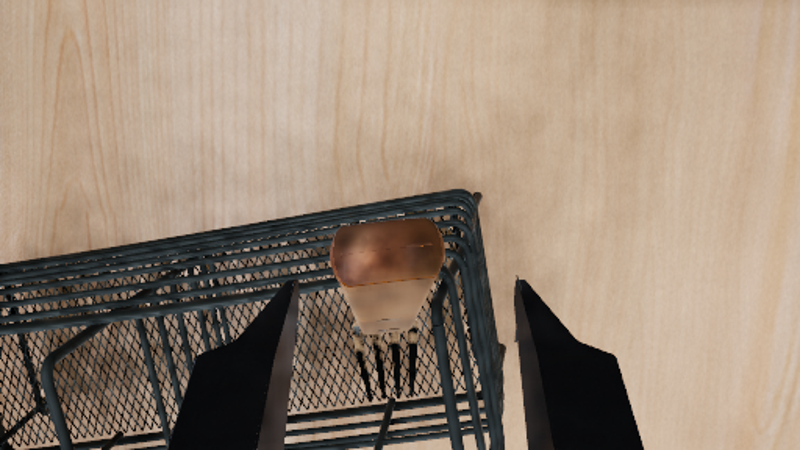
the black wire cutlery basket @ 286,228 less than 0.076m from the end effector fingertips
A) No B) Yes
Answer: A
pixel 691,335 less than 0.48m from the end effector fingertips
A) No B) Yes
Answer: B
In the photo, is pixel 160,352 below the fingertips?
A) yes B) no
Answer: A
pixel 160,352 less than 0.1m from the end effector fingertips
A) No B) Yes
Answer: A
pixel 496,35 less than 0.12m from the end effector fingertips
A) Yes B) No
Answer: B
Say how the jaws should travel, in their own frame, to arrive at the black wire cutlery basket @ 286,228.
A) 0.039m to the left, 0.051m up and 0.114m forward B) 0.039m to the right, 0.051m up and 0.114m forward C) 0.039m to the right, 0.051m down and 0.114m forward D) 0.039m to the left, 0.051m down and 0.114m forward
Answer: D
